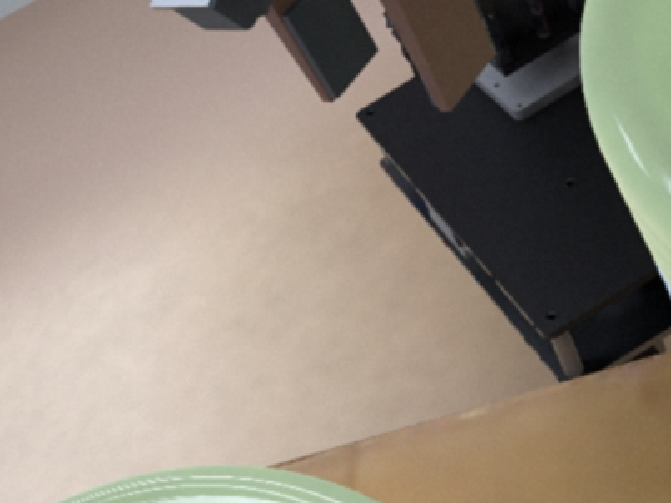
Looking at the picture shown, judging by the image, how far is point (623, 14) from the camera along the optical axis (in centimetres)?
35.5

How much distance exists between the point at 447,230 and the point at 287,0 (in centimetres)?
104.5

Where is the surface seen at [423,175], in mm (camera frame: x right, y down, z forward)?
(108, -93, 1373)

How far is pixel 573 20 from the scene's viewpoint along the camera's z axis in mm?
1375

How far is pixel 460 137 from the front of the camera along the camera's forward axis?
4.581 feet

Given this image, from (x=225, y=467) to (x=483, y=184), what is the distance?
35.95 inches

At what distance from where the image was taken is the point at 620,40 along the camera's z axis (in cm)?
34.5

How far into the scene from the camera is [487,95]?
143.3cm

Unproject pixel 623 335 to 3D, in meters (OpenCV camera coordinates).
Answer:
(0.308, 0.090, 1.202)

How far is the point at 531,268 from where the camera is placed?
119.4cm

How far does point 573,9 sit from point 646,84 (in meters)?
1.103

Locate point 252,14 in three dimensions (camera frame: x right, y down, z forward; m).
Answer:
(-0.023, -0.064, 0.301)

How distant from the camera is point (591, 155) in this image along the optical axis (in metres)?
1.278

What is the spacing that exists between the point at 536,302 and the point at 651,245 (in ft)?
2.753

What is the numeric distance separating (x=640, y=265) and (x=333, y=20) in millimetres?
837

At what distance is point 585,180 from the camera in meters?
1.255

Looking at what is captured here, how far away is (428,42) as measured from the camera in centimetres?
32.4
